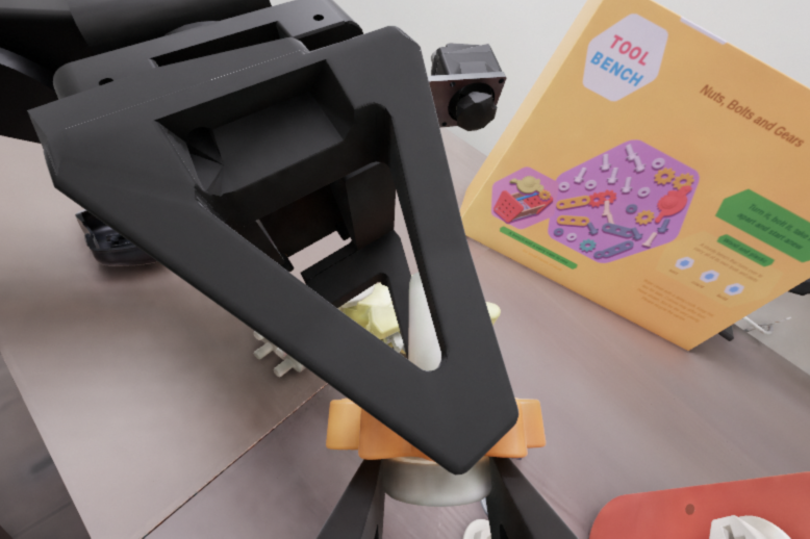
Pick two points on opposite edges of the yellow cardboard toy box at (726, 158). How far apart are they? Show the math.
Actual size: about 32.1 cm
Edge pixels: (634, 322), (776, 69)
Apparent size = sqrt((776 - 634)^2 + (322 - 69)^2) = 290 px
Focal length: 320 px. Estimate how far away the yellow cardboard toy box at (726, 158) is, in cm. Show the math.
Depth = focal length * actual size / apparent size = 320 * 32.1 / 290 = 35.4 cm
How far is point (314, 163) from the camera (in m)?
0.064
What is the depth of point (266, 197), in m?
0.063
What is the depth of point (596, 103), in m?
0.339
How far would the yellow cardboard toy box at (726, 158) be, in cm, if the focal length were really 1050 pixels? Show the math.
Depth = focal length * actual size / apparent size = 1050 * 32.1 / 290 = 116.2 cm
